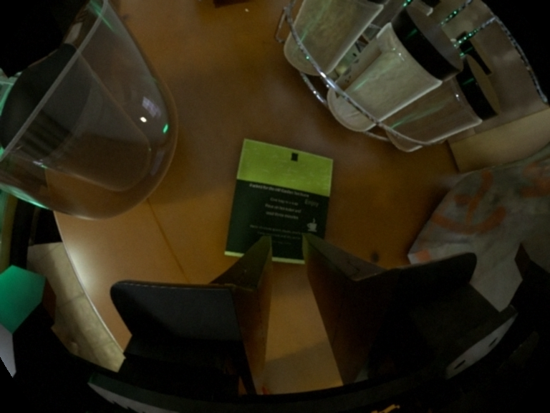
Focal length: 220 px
Between the wire spice rack at pixel (339,71) and the stemless wine glass at pixel (118,89), which is at greater depth?
Answer:
The wire spice rack
In this image, is the surface at (239,254) over 200 mm away from the camera? (Y/N)
Answer:
N
How far back from the lens is the surface at (278,114)?
Answer:
About 147 mm
please estimate depth for the surface at (437,236)
Answer:
About 147 mm
The stemless wine glass at pixel (118,89) and the surface at (239,254): distance?
Answer:
About 109 mm
camera to the surface at (309,331) distance pls
Answer:
About 141 mm
Check: the surface at (301,196) nearer than 340 mm to camera? (Y/N)
Answer:
Y
The surface at (274,157) closer than 200 mm to the lens? (Y/N)
Answer:
Y
